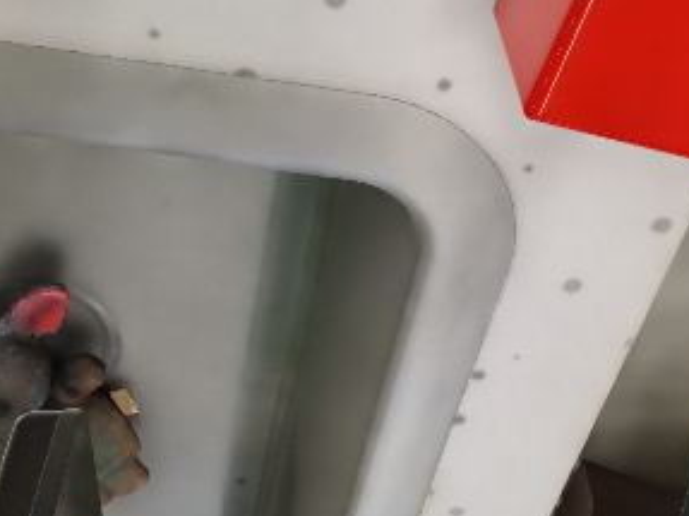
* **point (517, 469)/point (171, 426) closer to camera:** Point (517, 469)
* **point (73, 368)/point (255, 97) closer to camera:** Point (255, 97)
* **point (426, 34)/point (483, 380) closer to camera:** Point (426, 34)
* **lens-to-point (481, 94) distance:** 15 cm
